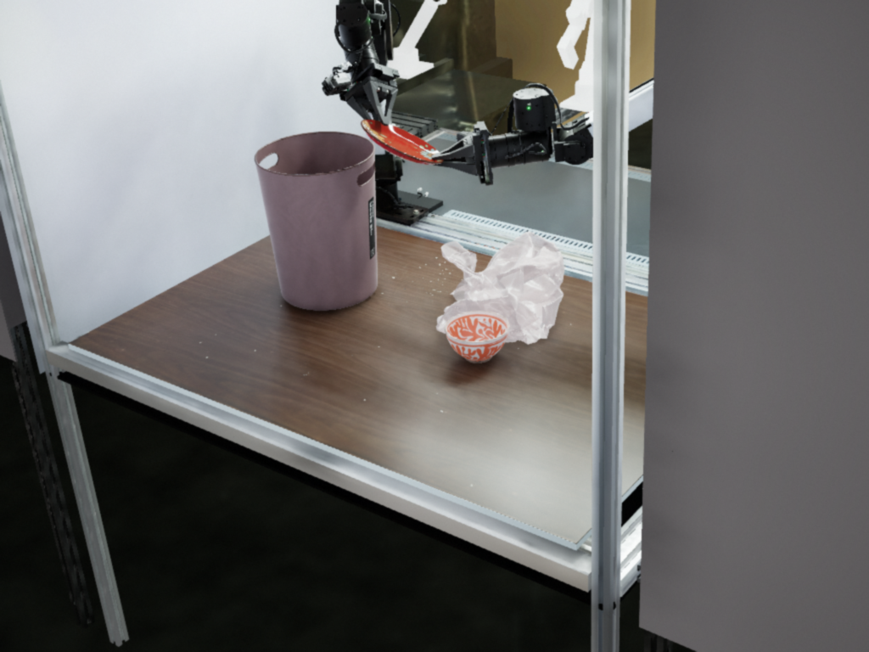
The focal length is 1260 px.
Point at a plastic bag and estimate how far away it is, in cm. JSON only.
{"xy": [525, 266], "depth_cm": 229.8}
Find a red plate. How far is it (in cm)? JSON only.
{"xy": [413, 149], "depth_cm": 224.1}
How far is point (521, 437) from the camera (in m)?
1.989
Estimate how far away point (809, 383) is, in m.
1.372
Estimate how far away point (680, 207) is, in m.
1.377
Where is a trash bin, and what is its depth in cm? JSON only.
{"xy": [310, 213], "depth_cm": 228.9}
